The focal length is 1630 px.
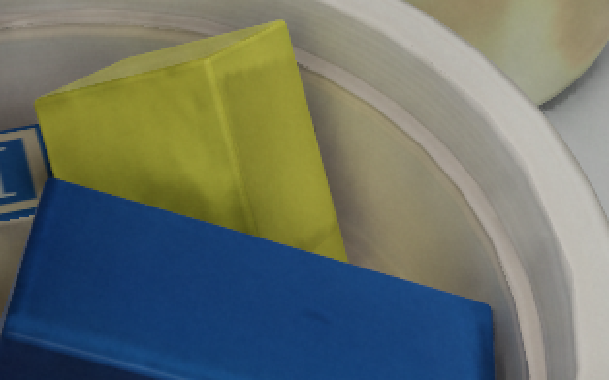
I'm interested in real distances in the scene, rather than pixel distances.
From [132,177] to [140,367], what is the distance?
0.043m

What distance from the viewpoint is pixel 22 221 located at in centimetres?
23.6

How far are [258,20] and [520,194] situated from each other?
0.178 ft

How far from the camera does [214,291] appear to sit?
20.4 centimetres

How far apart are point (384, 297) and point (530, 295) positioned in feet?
0.063

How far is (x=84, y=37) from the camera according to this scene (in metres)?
0.256

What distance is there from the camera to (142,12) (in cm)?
25.5

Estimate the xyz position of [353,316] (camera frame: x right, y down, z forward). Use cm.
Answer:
(0.6, 1.6, 21.0)

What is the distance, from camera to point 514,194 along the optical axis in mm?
221

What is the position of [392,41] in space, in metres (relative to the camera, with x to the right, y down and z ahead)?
(0.013, -0.022, 0.237)

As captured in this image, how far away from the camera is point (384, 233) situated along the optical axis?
0.248m

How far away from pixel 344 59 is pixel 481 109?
0.090 feet

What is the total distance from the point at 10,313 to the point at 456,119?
73mm

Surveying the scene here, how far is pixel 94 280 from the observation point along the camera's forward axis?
198 mm

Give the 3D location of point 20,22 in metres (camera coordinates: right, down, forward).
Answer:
(-0.045, -0.026, 0.254)

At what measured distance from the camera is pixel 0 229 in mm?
235

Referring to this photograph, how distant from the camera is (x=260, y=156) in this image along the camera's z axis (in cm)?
22.8
